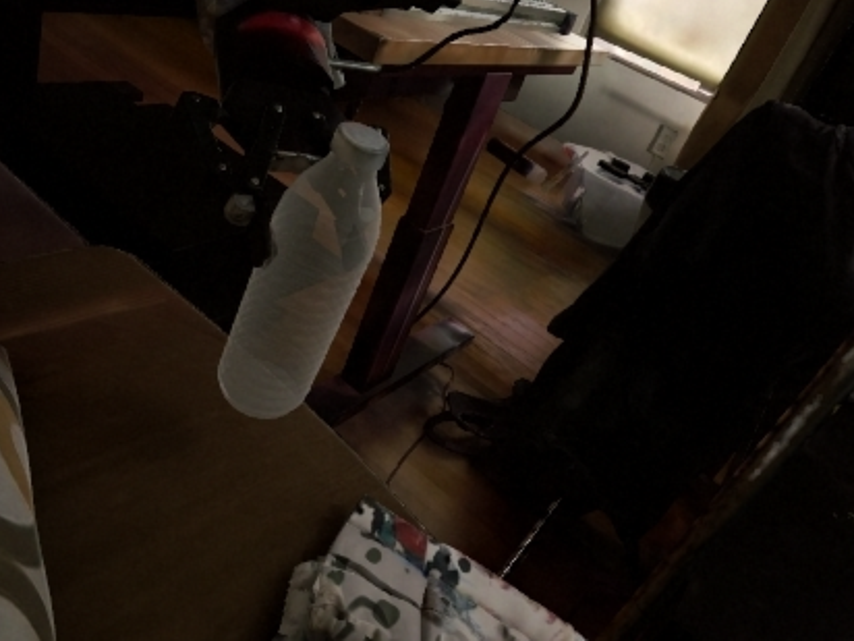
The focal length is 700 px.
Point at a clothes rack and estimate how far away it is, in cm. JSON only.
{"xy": [776, 449], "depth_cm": 53.2}
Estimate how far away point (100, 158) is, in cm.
127.5
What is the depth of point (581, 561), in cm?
118.5
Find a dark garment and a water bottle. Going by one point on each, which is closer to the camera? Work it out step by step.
Dark garment: pixel (763, 218), depth ≈ 107.2 cm
Water bottle: pixel (311, 235), depth ≈ 36.7 cm
Compare the depths: 36.7 < 107.2
Closer: water bottle
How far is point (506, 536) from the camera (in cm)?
117.0
